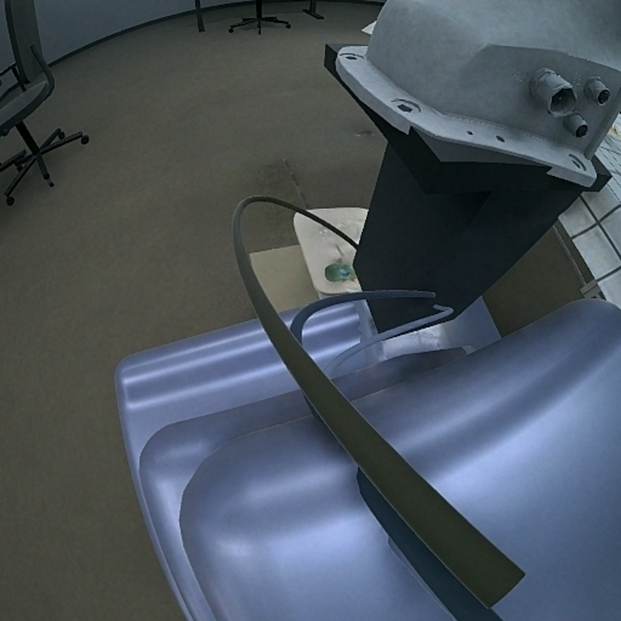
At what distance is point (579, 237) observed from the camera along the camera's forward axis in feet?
0.68

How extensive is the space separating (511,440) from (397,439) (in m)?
0.03

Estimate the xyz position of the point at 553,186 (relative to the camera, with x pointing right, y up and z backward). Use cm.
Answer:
(16.5, 8.5, -14.8)

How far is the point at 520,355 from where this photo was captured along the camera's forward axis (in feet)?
0.26

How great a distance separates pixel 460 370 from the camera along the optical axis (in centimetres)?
8.3

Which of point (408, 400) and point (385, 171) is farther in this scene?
point (385, 171)

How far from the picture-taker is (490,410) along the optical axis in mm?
66

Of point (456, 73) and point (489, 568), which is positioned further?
point (456, 73)

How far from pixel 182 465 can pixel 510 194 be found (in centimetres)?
26.2

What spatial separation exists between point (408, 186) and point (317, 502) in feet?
0.94

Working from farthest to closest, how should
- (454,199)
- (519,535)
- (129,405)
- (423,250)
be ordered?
(129,405) > (423,250) > (454,199) > (519,535)

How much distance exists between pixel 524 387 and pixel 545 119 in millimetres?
170

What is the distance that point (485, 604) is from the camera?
2.3 cm

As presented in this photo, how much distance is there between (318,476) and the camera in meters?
0.06

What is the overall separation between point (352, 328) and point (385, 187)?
0.23m

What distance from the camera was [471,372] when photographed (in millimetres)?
79

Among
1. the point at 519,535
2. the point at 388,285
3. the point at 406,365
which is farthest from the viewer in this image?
the point at 388,285

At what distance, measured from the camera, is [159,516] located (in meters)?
0.11

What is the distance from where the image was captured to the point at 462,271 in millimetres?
285

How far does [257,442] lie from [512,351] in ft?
0.27

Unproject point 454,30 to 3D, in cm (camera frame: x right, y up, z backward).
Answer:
(6.9, 13.5, -9.1)

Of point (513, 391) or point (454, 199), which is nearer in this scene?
point (513, 391)

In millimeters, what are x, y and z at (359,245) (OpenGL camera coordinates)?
(74, 98, -449)
